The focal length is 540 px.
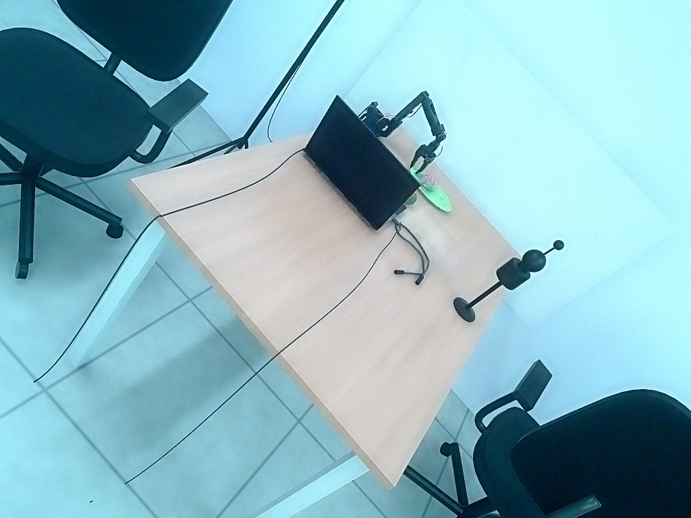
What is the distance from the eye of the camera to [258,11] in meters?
2.46

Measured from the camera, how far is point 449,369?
1.45 metres

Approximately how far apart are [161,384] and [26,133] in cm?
83.4

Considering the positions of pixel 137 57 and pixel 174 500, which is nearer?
pixel 174 500

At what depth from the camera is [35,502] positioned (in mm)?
1331

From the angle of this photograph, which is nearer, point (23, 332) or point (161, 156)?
point (23, 332)

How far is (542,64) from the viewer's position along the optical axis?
2.00 m

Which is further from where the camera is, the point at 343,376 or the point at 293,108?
the point at 293,108

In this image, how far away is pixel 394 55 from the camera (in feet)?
7.34

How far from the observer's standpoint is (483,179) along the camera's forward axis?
2235 millimetres

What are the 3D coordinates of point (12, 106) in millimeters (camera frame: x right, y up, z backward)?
(-868, 396, -1401)

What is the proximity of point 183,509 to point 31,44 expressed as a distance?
4.684 feet

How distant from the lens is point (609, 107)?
76.36 inches

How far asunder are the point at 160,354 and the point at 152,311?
16.5 cm

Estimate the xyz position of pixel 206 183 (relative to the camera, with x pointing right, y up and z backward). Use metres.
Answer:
(-0.336, 0.183, -1.296)

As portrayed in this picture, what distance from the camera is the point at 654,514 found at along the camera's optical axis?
54.27 inches

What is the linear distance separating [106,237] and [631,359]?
6.911 ft

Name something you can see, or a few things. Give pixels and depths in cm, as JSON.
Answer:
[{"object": "black laptop", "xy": [364, 174], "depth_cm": 155.1}, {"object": "black cable", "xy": [424, 270], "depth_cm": 163.9}]
